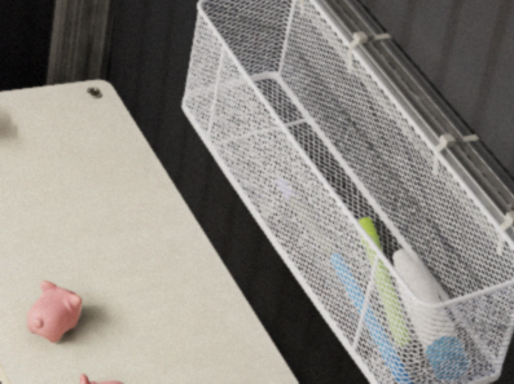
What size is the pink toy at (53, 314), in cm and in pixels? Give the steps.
True size ≈ 3.9 cm
Edges: (44, 337), (65, 288)
Size in the image = √((65 − 44)² + (337 − 288)²) = 53 px
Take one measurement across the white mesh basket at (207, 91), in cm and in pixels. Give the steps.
True size ≈ 15.0 cm
Edges: (275, 248), (421, 129)
Size in the image = √((421 − 275)² + (248 − 129)²) = 188 px
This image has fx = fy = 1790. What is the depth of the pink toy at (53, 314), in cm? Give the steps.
Depth = focal length × true size ÷ size in the image = 1790 × 3.9 ÷ 53 = 131.7 cm
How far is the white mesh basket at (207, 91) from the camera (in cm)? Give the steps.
Depth = focal length × true size ÷ size in the image = 1790 × 15.0 ÷ 188 = 142.8 cm
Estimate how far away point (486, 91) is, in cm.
135.4
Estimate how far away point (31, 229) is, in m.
1.365
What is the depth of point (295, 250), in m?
1.391
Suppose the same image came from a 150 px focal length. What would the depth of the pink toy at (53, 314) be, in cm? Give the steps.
Depth = focal length × true size ÷ size in the image = 150 × 3.9 ÷ 53 = 11.0 cm
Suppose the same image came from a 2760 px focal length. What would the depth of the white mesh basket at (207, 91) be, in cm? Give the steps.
Depth = focal length × true size ÷ size in the image = 2760 × 15.0 ÷ 188 = 220.2 cm
